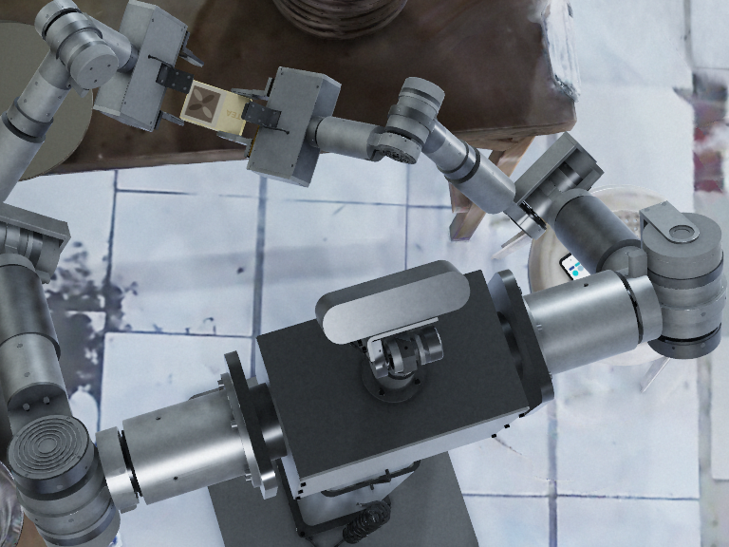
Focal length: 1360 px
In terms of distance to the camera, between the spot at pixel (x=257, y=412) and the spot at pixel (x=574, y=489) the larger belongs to the spot at pixel (x=574, y=489).
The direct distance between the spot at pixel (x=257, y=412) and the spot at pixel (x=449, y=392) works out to 0.22 m.
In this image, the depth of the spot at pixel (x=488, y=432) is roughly 1.68 m.
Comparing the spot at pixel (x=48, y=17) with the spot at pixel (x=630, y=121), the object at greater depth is the spot at pixel (x=630, y=121).
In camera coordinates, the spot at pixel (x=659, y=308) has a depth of 1.62 m.
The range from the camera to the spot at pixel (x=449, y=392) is 1.53 m.
